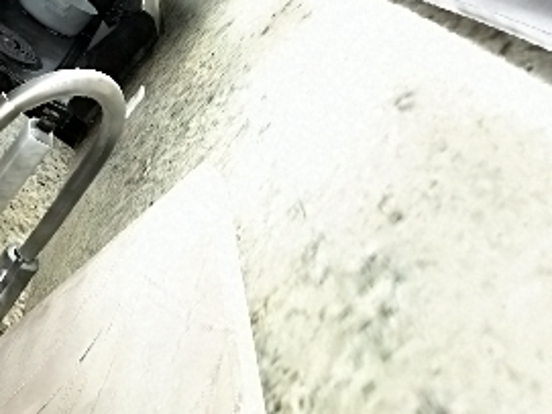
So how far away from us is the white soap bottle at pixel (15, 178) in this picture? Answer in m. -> 0.792 meters.
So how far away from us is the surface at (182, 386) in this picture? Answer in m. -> 0.282 meters.
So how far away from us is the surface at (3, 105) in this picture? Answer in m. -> 0.466 meters.
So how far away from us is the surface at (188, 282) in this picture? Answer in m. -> 0.360 meters.
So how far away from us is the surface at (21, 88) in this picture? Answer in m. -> 0.477 meters.
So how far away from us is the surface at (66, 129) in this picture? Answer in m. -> 1.309 meters.
